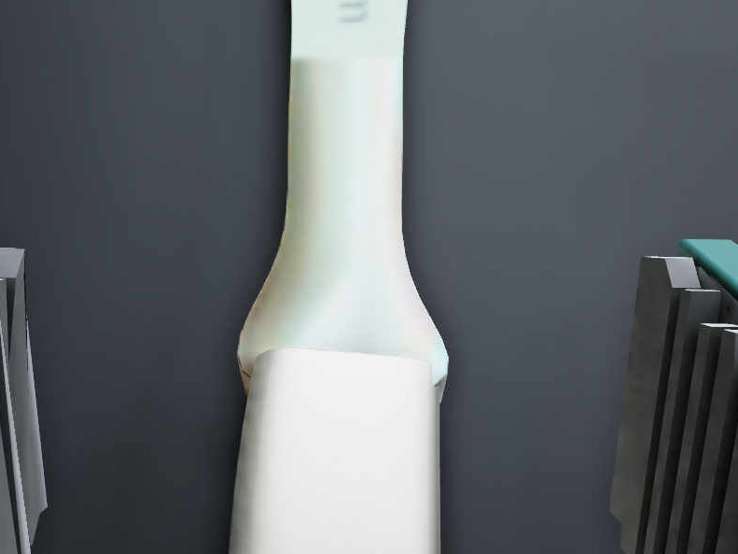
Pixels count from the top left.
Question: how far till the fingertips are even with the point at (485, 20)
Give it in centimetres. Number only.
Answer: 7.6

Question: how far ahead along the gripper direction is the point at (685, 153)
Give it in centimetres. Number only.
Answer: 5.8

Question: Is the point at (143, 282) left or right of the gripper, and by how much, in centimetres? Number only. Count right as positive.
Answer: -2.4

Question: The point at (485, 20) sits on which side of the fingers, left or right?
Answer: right

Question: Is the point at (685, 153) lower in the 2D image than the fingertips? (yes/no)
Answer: no

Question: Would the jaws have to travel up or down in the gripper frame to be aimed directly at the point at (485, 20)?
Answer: up

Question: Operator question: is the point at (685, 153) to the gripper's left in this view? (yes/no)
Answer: no

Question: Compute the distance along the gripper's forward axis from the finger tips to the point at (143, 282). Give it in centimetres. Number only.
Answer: 4.2

